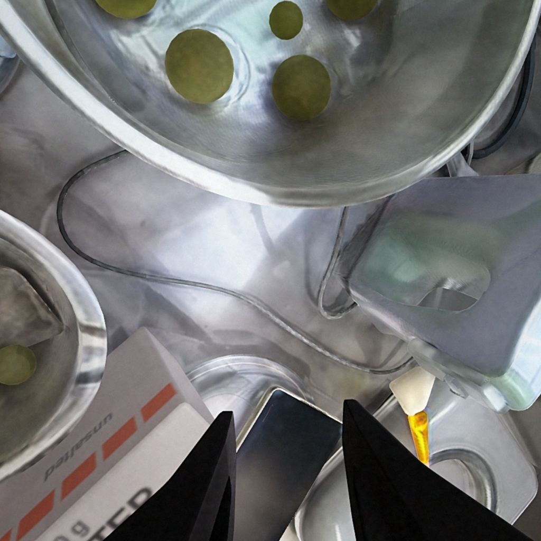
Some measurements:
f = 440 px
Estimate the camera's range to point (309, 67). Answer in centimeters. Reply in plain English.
The camera sees point (309, 67) at a depth of 24.4 centimeters.

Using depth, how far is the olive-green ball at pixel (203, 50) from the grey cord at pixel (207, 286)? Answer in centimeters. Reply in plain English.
The segment joining the olive-green ball at pixel (203, 50) and the grey cord at pixel (207, 286) has a length of 16.4 centimeters.

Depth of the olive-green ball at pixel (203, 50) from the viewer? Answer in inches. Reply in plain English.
The olive-green ball at pixel (203, 50) appears at a camera distance of 8.7 inches.

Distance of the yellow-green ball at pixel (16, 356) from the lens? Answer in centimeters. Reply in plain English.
The yellow-green ball at pixel (16, 356) has a depth from the camera of 21.3 centimeters.

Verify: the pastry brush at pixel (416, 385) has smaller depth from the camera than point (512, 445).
Yes.

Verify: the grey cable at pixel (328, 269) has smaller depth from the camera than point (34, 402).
No.

